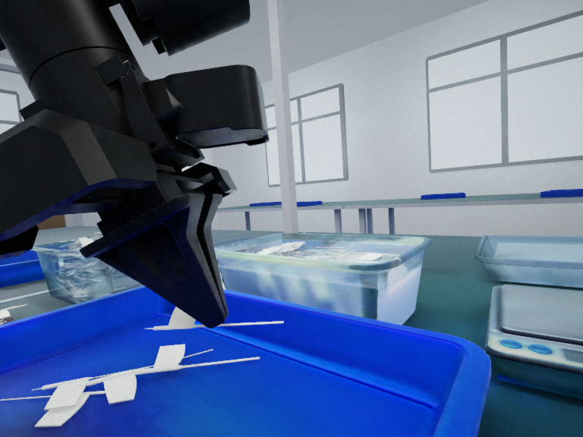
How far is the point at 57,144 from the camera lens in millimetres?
87

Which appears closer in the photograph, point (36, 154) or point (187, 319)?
point (36, 154)

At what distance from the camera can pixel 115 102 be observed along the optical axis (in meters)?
0.155

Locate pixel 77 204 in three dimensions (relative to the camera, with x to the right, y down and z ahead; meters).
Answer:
(-0.077, -0.005, 0.113)

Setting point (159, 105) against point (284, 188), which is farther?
point (284, 188)

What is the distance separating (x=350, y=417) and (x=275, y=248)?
19.5cm

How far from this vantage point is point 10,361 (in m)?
0.227

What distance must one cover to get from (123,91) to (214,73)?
4.8 cm

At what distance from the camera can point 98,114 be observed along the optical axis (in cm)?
15.2

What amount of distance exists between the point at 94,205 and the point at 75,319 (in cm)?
19.5

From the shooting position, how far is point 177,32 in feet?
0.583

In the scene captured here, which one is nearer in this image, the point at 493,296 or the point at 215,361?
the point at 215,361

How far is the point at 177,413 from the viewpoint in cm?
16.9

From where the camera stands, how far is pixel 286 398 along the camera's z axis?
175 millimetres

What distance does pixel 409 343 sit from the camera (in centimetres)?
17.6

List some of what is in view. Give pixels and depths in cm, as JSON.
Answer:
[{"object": "translucent plastic tray", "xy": [544, 258], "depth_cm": 36.1}, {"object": "white tabbed rod", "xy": [60, 417], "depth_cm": 16.9}]

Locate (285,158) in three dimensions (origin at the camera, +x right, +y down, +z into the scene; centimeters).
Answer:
(-1.8, -16.3, 86.3)

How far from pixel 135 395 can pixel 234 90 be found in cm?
18.3
